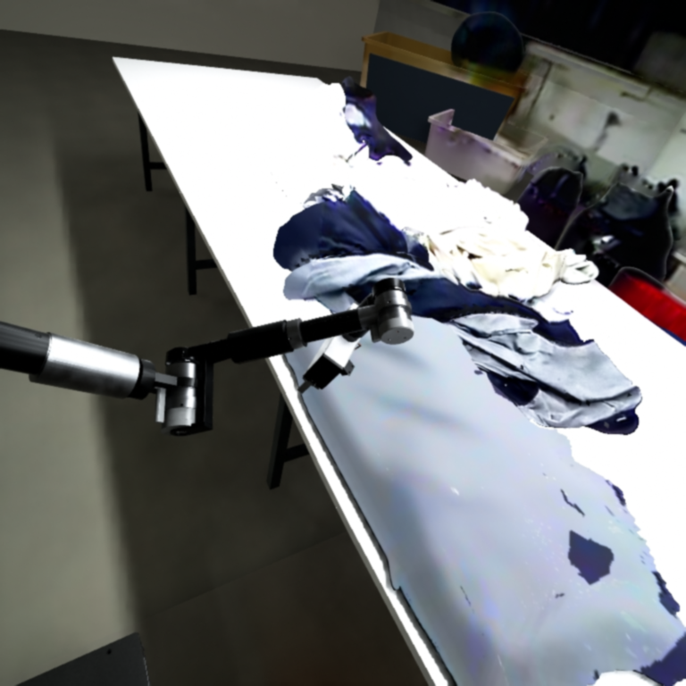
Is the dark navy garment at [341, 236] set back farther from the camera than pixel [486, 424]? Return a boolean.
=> True
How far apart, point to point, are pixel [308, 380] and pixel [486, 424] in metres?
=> 0.423 meters
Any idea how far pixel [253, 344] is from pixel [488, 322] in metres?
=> 0.751 meters
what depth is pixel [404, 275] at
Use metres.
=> 1.279 meters
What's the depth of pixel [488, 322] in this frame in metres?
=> 1.210 meters
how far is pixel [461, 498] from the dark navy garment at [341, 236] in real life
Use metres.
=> 0.875 meters
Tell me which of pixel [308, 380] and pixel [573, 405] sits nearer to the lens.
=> Pixel [308, 380]
